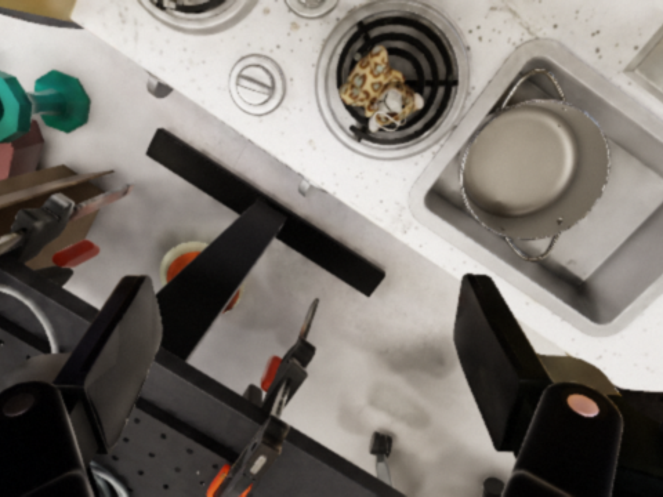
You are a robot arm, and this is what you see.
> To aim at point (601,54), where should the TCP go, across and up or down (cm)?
The in-plane displacement between the gripper axis and point (601,54) amounts to 23.6 cm right and 2.6 cm up.
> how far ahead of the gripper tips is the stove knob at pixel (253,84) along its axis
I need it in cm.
Ignoring sideways offset, the stove knob at pixel (253,84) is ahead of the fingertips along the gripper's pointing direction by 30.9 cm.
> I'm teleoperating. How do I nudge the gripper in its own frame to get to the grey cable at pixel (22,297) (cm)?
The TCP reaches the grey cable at pixel (22,297) after a tool-frame translation of 21.0 cm left, 12.1 cm down and 16.0 cm forward.
